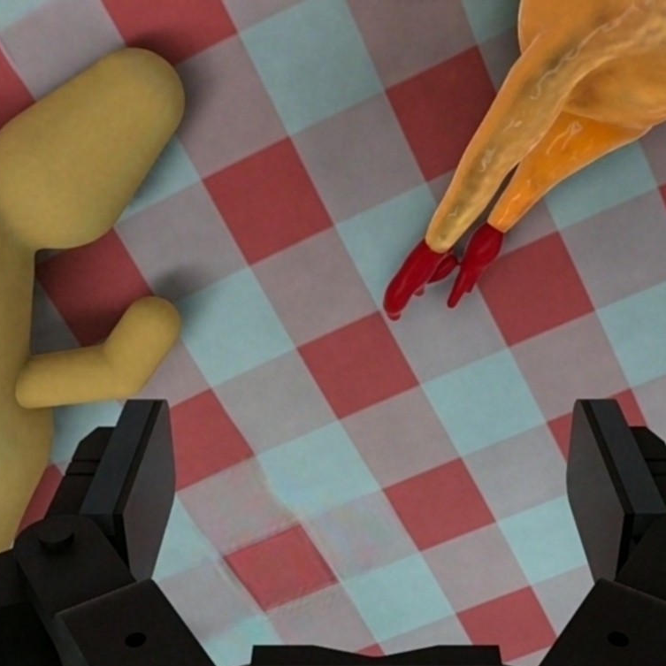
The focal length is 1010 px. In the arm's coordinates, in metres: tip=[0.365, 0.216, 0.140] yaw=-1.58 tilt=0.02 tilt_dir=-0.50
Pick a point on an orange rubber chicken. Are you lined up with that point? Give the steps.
Orange rubber chicken: pixel (632, 60)
Where the gripper would land: (359, 141)
Error right in the image ≈ 0.087 m
Error up in the image ≈ 0.040 m
Image right, in the arm's axes = (cos(yaw), sin(yaw)) = (cos(-1.58), sin(-1.58)) = (-0.009, -1.000)
Image up, in the arm's axes = (-sin(yaw), cos(yaw)) = (1.000, -0.009)
Move = error right × image right + error up × image up = 0.087 × (-0.009, -1.000) + 0.040 × (1.000, -0.009) = (0.039, -0.087) m
Goal = tip + move = (0.365, 0.216) + (0.039, -0.087) = (0.404, 0.129) m
Length of the move = √(0.039² + (-0.087)²) = 0.095 m
Lined up (within 0.02 m)? 0.095 ≥ 0.02, so no
